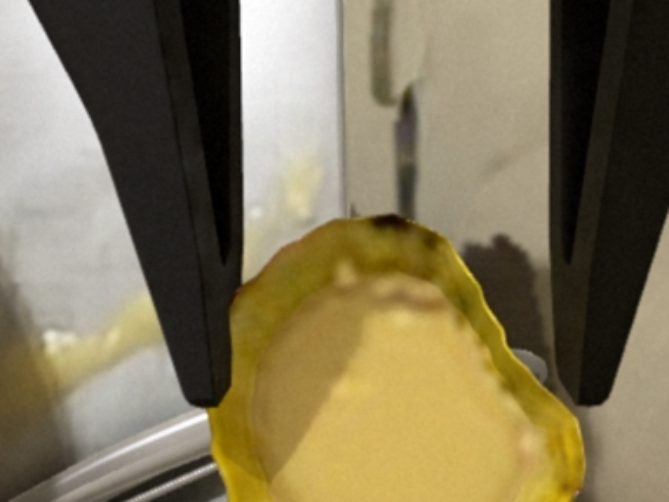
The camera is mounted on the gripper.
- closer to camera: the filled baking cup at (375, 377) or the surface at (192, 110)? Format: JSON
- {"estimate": "surface at (192, 110)"}
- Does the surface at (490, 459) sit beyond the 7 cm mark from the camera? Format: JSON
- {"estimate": true}
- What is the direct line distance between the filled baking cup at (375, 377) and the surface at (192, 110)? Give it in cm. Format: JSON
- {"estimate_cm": 4.1}
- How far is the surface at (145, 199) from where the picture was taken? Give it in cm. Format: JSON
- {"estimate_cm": 9.0}
